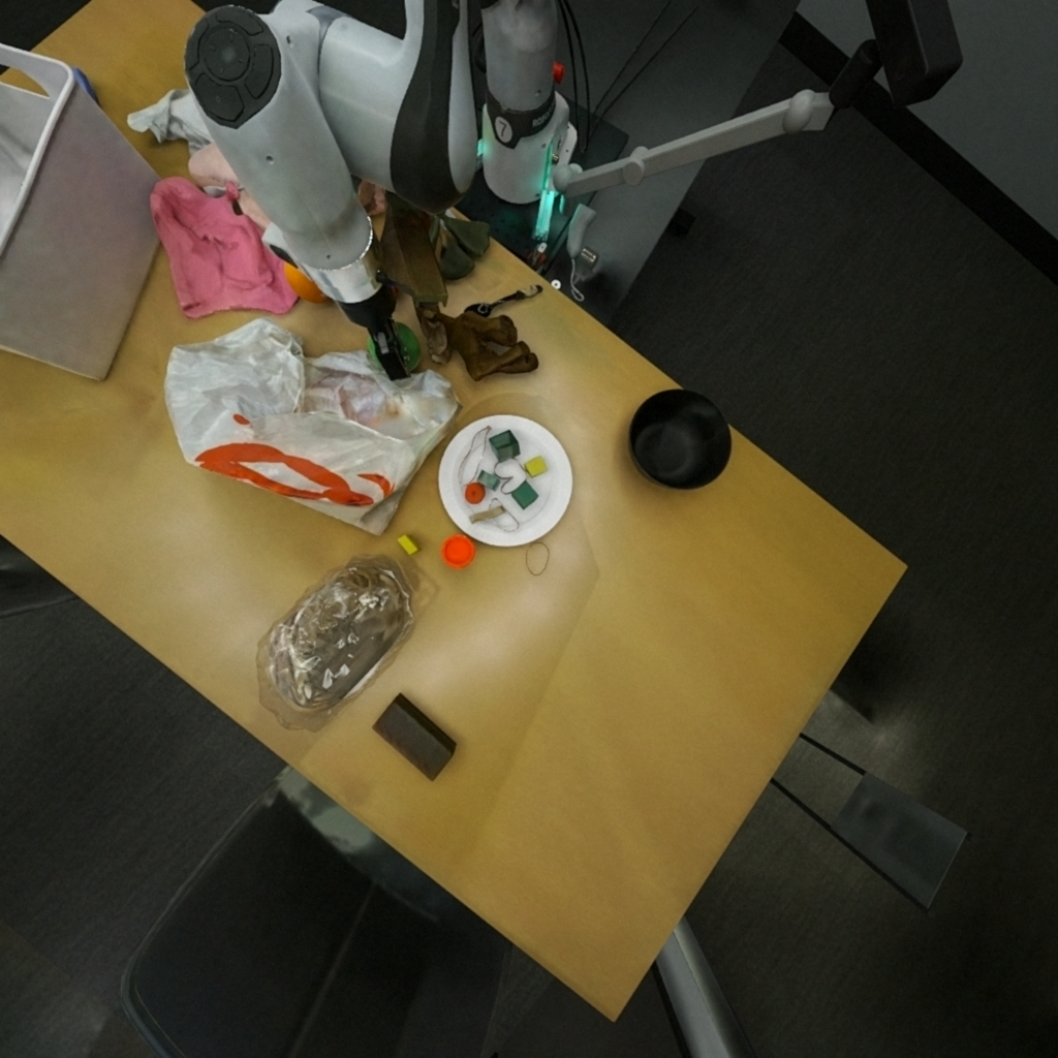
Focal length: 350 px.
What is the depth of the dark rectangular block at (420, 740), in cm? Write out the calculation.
Real size ≈ 12.5 cm
Edges: (385, 709), (446, 763)
Size in the image = sqrt((446 - 385)^2 + (763 - 709)^2) = 81 px
Distance = focal length * real size / size in the image = 350 * 12.5 / 81 = 54.0 cm
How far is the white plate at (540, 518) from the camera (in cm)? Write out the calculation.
Real size ≈ 22.5 cm
Edges: (439, 480), (572, 480)
Size in the image = 572 - 439 = 133 px
Distance = focal length * real size / size in the image = 350 * 22.5 / 133 = 59.2 cm
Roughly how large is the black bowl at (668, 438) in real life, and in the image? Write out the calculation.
Real size ≈ 16.7 cm
Edges: (627, 439), (731, 439)
Size in the image = 731 - 627 = 104 px
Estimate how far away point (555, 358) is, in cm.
63.5
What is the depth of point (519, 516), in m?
0.604
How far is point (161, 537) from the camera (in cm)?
56.6
